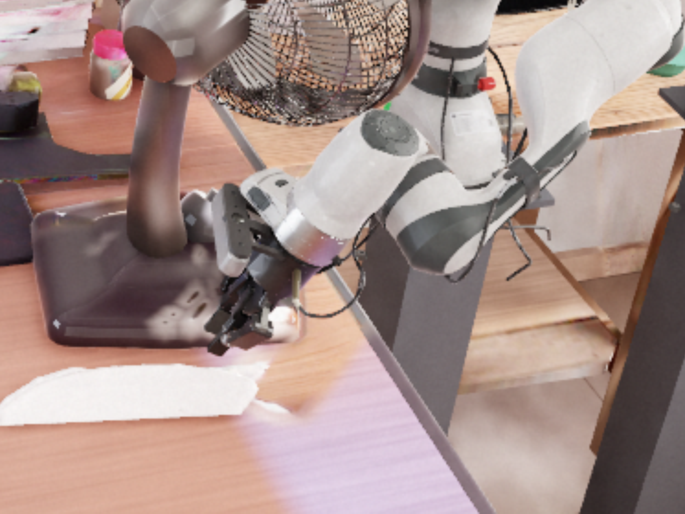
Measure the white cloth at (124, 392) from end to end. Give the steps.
Actual span ~ 30.9 cm
Edge pixels: (5, 398), (256, 386)
Apparent span = sqrt((256 - 5)**2 + (398 - 386)**2) = 251 px
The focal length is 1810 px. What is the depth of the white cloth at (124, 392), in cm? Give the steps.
Depth = focal length * actual span / apparent span = 1810 * 30.9 / 251 = 222.8 cm
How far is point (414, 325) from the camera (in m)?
2.685
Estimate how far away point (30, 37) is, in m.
2.814
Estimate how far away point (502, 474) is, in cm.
349.8
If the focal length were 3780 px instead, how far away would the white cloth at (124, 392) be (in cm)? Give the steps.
Depth = focal length * actual span / apparent span = 3780 * 30.9 / 251 = 465.3 cm
